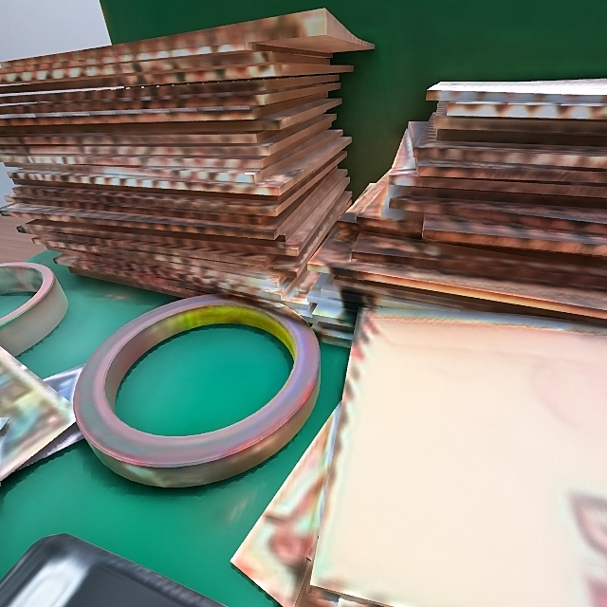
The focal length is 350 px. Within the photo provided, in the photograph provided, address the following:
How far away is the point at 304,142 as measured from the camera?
21.3 centimetres

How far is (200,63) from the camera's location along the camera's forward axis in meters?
0.15

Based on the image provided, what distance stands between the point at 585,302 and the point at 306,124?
0.551 feet

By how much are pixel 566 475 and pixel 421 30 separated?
250 millimetres

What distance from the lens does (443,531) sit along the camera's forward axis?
0.298 feet

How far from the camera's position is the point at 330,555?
0.292ft

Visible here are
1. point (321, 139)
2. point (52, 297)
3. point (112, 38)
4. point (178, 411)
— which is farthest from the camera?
point (112, 38)

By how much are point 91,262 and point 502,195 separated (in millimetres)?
229

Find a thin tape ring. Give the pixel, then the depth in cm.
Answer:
(149, 456), 11.0 cm

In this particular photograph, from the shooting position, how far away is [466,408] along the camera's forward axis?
0.367 feet

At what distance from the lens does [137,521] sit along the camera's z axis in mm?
109

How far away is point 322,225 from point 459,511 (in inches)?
6.43

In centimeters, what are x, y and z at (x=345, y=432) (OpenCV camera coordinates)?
(1.4, 4.2, 11.4)

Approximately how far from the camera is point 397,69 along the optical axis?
23.3 centimetres

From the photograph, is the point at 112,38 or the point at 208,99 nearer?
the point at 208,99

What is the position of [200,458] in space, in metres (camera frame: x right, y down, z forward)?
(-0.032, 0.048, 0.109)

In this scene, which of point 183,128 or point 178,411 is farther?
point 183,128

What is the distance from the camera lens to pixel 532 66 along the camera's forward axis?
8.34 inches
